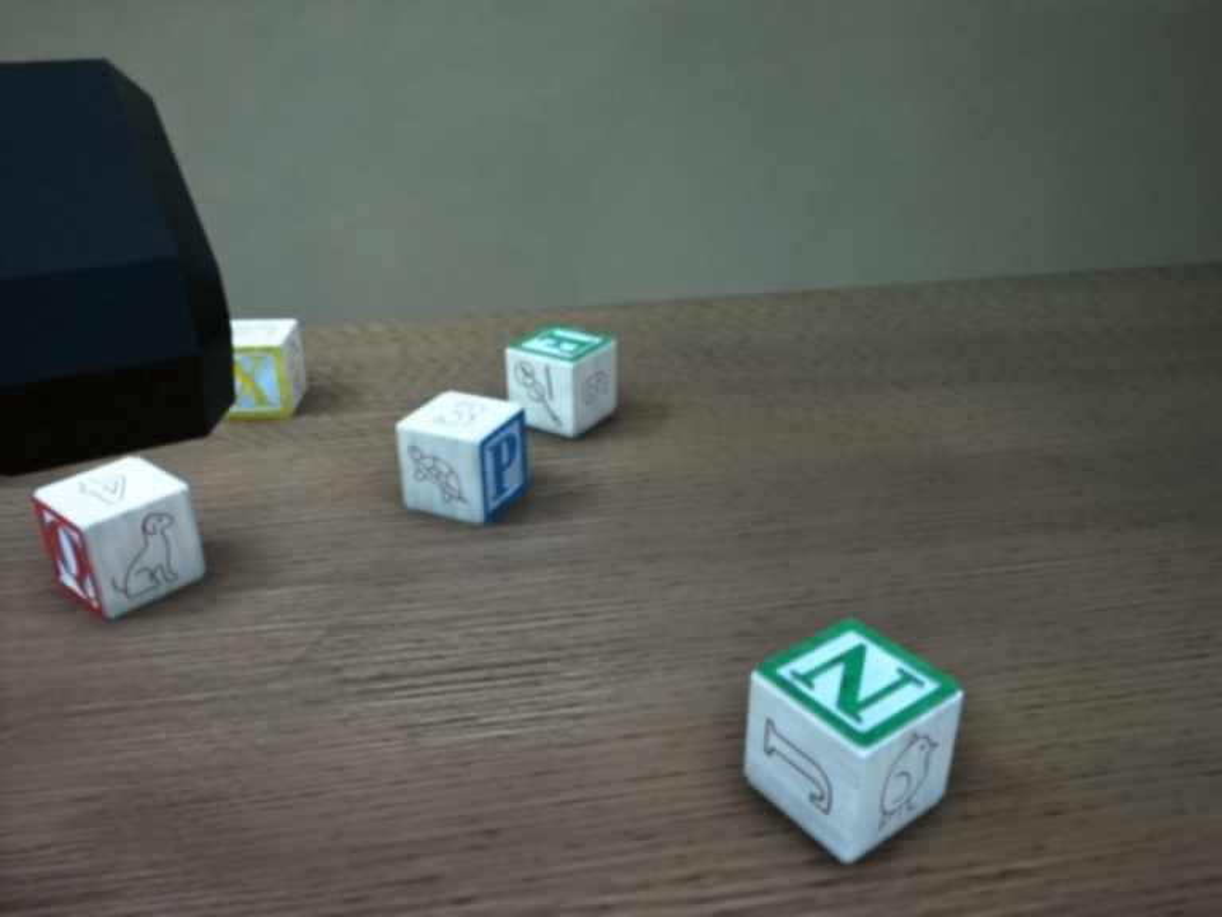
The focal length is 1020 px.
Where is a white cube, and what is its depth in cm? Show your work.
Position in the image: (126, 548)
Endpoints: (51, 562), (193, 512)
Apparent size = sqrt((193 - 51)^2 + (562 - 512)^2) = 151 px
Actual size ≈ 4.2 cm
Distance from the camera = focal length * actual size / apparent size = 1020 * 4.2 / 151 = 28.4 cm
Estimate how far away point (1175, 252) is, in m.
0.573
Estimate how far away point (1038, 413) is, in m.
0.392
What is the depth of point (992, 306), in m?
0.509
